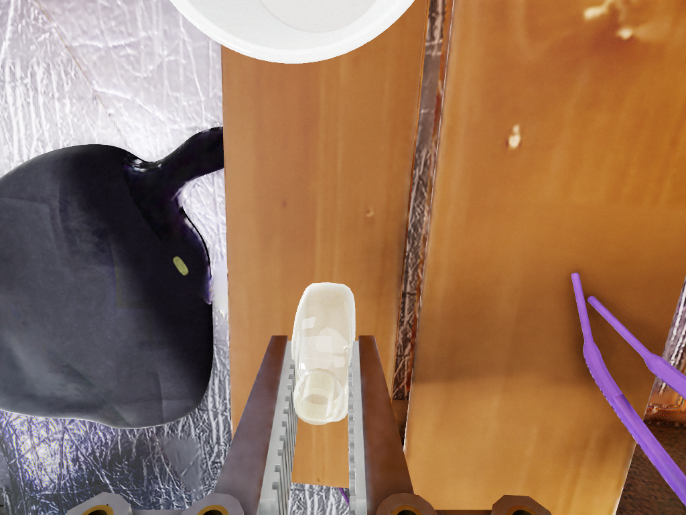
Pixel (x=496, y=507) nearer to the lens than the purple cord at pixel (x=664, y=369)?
yes
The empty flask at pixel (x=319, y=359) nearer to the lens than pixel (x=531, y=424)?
yes
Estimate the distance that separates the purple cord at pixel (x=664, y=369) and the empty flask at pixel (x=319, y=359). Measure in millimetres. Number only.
87
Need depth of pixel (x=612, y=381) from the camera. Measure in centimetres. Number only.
13.1
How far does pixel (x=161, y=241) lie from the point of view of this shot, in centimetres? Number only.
24.3
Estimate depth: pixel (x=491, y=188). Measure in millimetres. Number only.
132
